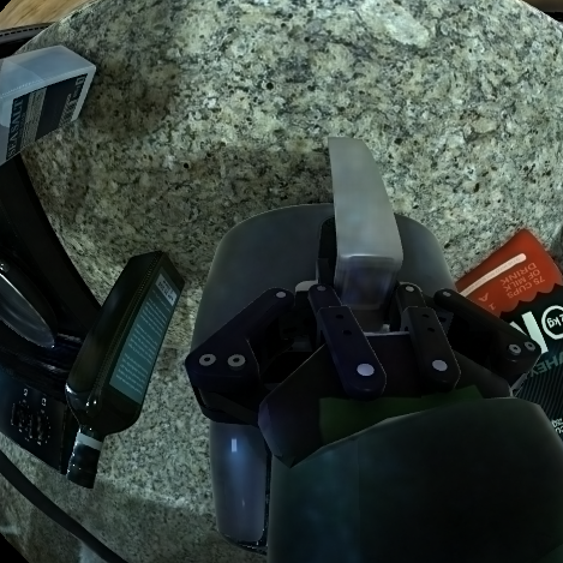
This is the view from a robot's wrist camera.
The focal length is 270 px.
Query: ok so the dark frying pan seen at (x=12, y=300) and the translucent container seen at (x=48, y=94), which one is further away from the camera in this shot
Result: the dark frying pan
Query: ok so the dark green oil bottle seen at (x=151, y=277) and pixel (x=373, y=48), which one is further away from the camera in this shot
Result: the dark green oil bottle seen at (x=151, y=277)
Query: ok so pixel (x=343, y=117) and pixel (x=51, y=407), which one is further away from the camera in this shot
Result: pixel (x=51, y=407)
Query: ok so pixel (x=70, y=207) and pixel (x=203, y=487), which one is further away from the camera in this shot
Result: pixel (x=203, y=487)
